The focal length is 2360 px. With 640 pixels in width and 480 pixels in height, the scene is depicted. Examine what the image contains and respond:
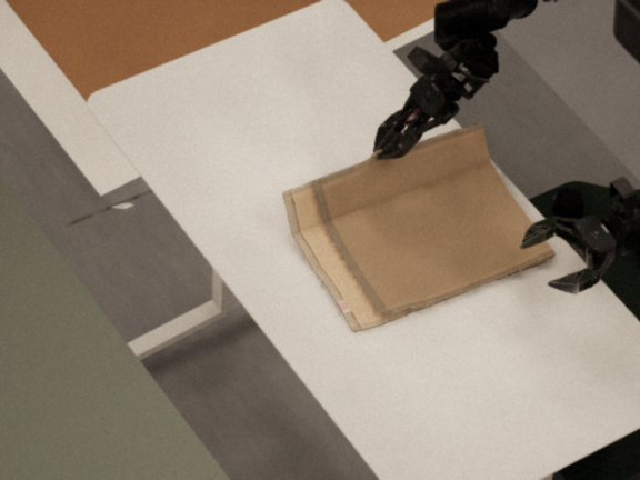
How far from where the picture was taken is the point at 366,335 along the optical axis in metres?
4.22

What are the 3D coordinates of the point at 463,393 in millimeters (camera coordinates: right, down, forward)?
(252, 270, 4138)

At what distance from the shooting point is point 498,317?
4.26m

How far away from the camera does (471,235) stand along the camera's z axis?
437.6 centimetres

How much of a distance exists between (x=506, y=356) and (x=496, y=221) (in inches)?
12.37

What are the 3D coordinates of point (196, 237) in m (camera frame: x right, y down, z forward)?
(-0.228, -0.005, 4.354)

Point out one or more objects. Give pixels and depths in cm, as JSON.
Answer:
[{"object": "brown folded sheet", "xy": [360, 228], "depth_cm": 436.4}]

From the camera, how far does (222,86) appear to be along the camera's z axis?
15.153ft

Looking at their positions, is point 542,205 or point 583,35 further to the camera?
point 583,35

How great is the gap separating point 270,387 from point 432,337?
969 millimetres

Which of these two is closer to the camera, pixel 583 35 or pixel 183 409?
pixel 183 409

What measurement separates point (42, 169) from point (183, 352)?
2.088 ft

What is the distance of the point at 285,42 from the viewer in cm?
470.8

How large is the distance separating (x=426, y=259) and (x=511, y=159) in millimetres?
1313

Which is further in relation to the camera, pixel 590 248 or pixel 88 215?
pixel 88 215

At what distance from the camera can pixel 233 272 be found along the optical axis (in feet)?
14.11

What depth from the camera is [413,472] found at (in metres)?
4.02

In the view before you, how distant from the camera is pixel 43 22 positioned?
5.83 m
